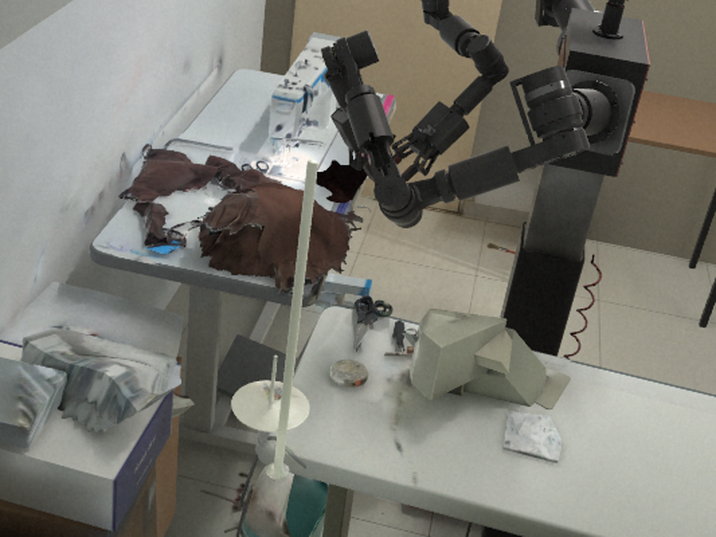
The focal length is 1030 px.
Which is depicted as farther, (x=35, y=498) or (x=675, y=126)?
(x=675, y=126)

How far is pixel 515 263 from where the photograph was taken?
2.59 meters

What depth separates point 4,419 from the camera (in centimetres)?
187.3

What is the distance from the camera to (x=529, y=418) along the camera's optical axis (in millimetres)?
1989

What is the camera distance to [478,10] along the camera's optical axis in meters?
3.85

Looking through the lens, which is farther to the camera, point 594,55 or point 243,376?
point 243,376

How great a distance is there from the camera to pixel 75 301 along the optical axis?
7.702ft

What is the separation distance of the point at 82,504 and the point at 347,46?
3.341 feet

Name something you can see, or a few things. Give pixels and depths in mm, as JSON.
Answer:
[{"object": "grey rectangular case", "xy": [3, 387], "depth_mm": 1947}, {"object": "brown garment", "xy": [237, 215], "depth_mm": 2301}, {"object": "grey mottled slab", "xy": [536, 430], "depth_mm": 1960}]

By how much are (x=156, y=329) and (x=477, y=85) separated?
3.040ft

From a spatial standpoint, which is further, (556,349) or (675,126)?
(675,126)

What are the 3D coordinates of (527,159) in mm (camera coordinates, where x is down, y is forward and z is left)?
(-207, 1956, -320)

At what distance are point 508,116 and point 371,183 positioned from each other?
2.086 ft

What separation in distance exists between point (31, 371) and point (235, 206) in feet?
1.95

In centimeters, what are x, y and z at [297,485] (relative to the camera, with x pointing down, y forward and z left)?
(52.3, 248.1, 14.6)

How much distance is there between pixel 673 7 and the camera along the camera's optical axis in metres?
3.73

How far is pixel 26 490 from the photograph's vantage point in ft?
6.34

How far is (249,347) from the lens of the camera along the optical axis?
3.20 metres
